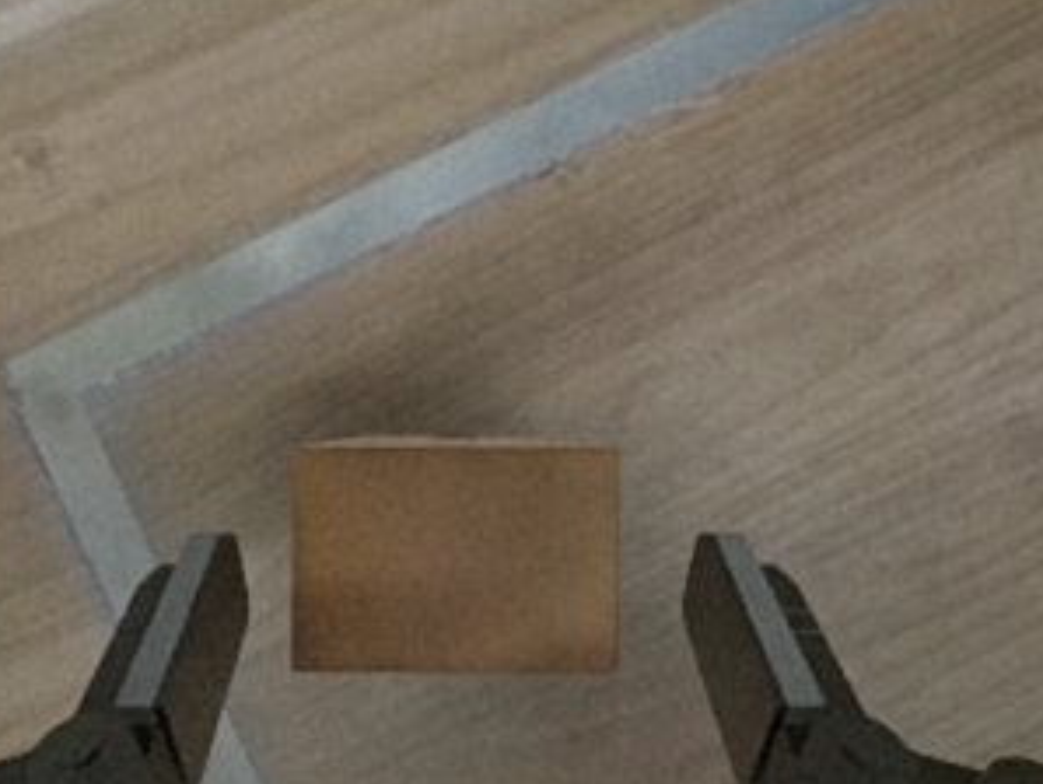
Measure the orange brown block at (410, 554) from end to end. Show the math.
True size ≈ 5.4 cm
Endpoints: (290, 554), (618, 554)
Size in pixels = 618 - 290 = 328 px
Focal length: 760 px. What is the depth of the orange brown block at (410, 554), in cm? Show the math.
Distance from the camera = focal length · true size / size in pixels = 760 · 5.4 / 328 = 12.5 cm
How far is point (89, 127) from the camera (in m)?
0.224
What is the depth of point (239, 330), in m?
0.225
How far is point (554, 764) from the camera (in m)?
0.227
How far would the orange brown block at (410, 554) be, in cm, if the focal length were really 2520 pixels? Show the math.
Distance from the camera = focal length · true size / size in pixels = 2520 · 5.4 / 328 = 41.5 cm
